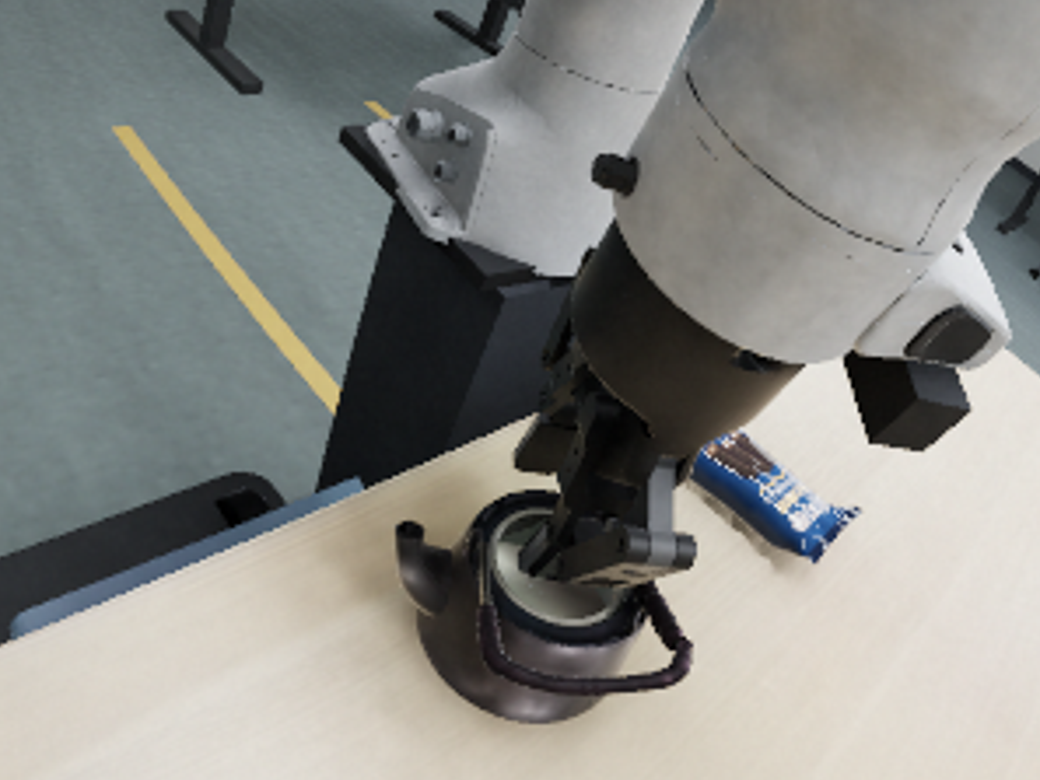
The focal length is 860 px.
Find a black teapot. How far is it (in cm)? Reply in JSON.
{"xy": [537, 634], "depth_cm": 30.6}
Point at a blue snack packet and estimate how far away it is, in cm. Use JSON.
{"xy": [775, 519], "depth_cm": 45.3}
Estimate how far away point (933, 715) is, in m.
0.41
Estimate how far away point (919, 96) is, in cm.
16.1
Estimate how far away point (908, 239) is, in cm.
18.8
